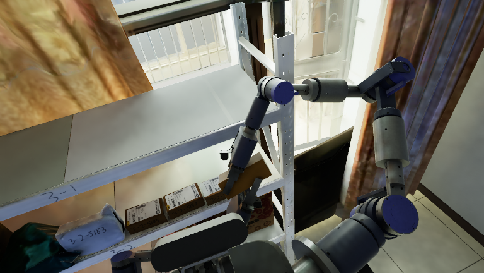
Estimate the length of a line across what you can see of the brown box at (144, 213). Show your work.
Actual size ≈ 9.7 cm
Endpoints: (141, 204), (149, 228)
Size in pixels = sqrt((149 - 141)^2 + (228 - 204)^2) = 25 px
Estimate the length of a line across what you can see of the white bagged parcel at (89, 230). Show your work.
Actual size ≈ 14.1 cm
Endpoints: (83, 217), (99, 250)
Size in pixels = sqrt((99 - 83)^2 + (250 - 217)^2) = 37 px
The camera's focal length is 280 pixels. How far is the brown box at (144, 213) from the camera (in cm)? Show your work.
Distance = focal length * actual size / size in pixels = 280 * 9.7 / 25 = 108.6 cm
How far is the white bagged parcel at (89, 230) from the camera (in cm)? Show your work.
Distance = focal length * actual size / size in pixels = 280 * 14.1 / 37 = 106.7 cm
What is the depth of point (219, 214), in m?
1.325
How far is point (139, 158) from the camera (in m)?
0.842
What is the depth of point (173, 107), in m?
1.030
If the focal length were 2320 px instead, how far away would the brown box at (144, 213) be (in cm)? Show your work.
Distance = focal length * actual size / size in pixels = 2320 * 9.7 / 25 = 900.2 cm
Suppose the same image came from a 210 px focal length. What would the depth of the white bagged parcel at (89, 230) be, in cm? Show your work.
Distance = focal length * actual size / size in pixels = 210 * 14.1 / 37 = 80.0 cm
